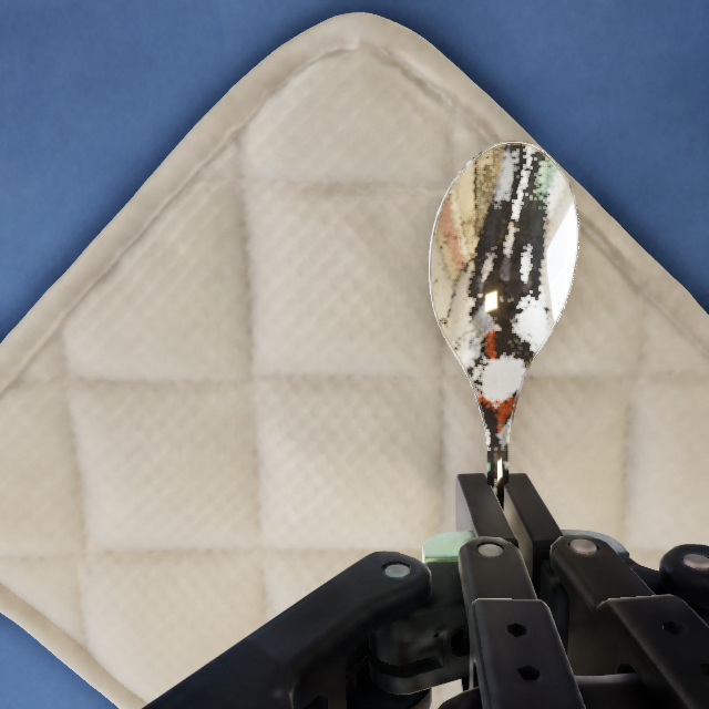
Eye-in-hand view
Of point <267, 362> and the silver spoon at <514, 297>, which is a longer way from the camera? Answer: Of the two, point <267, 362> and the silver spoon at <514, 297>, the farther is point <267, 362>.
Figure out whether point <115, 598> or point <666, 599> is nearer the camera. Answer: Of point <666, 599> and point <115, 598>, the camera is closer to point <666, 599>.
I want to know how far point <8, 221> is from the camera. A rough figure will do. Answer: From where the picture was taken, point <8, 221> is about 19 cm away.
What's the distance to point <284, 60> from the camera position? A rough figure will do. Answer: The depth at point <284, 60> is 17 cm.
